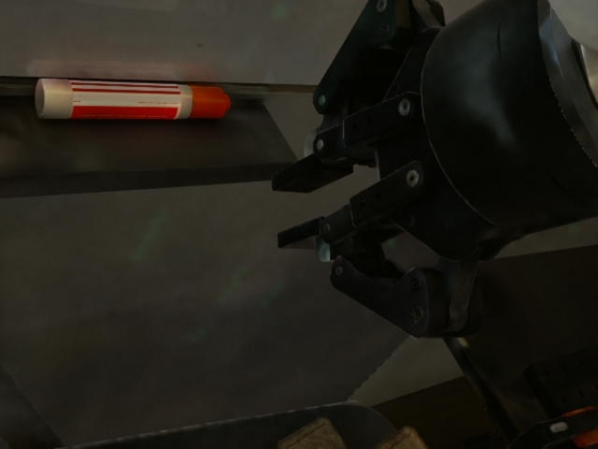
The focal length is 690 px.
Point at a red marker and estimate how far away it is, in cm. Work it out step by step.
Location: (78, 98)
Edges: (34, 98), (192, 98)
Size in the image = 192 - 34 = 158 px
Real size ≈ 9.8 cm
Depth = focal length × real size / size in the image = 690 × 9.8 / 158 = 42.8 cm
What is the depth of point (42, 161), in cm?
39.2
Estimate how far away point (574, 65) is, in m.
0.169
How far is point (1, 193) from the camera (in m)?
0.361
